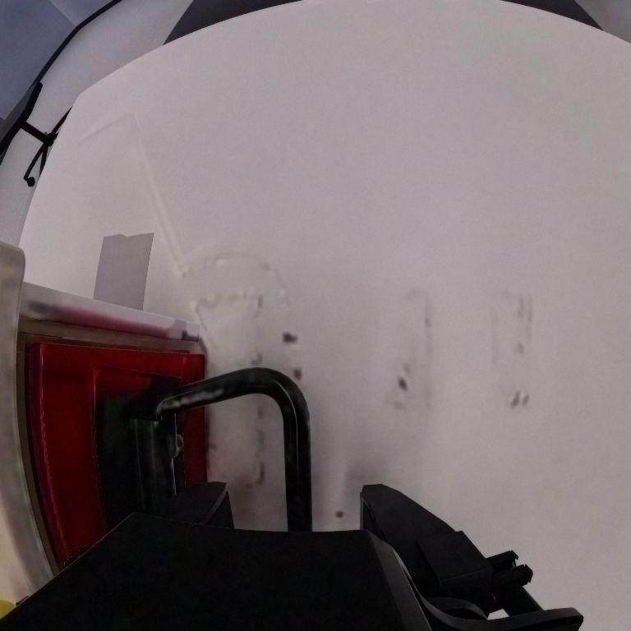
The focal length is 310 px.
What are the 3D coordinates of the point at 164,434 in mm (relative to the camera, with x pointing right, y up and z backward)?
(-51, -40, -90)

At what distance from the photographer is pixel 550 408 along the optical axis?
0.105 m

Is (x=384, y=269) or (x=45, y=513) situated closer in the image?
(x=45, y=513)

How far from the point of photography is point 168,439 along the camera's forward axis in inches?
3.59

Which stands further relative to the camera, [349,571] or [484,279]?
[484,279]

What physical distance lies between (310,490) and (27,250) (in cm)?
32.1

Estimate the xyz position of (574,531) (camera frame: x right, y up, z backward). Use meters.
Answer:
(0.133, -0.111, -0.089)

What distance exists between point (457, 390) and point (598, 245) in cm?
10.9

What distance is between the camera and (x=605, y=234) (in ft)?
0.350

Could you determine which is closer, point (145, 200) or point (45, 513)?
point (45, 513)

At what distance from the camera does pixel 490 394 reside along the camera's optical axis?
0.369ft

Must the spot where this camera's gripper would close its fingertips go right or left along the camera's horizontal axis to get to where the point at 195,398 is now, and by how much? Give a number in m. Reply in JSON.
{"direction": "left", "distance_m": 0.033}

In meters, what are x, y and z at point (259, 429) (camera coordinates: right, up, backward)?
(-0.025, -0.051, -0.131)

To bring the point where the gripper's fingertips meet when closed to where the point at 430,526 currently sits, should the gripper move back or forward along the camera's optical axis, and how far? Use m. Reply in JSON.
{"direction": "back", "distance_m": 0.026}

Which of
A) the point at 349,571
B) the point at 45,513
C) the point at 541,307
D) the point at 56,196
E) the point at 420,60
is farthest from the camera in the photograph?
the point at 56,196

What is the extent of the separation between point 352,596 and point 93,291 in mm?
215

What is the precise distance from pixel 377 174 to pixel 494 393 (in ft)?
0.371

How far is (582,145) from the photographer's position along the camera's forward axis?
114mm

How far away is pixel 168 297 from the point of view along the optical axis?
0.150 metres

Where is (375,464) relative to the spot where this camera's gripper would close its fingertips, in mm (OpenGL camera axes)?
(31, 0, -39)

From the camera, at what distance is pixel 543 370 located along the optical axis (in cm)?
10.8

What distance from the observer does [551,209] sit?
0.116m

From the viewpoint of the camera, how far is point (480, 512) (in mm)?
105

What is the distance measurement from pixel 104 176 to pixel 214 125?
0.331 ft

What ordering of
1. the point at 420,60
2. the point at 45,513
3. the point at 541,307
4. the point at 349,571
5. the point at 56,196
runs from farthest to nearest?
the point at 56,196
the point at 420,60
the point at 541,307
the point at 45,513
the point at 349,571

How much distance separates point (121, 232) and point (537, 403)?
249mm

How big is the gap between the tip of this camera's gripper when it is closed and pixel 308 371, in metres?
0.064
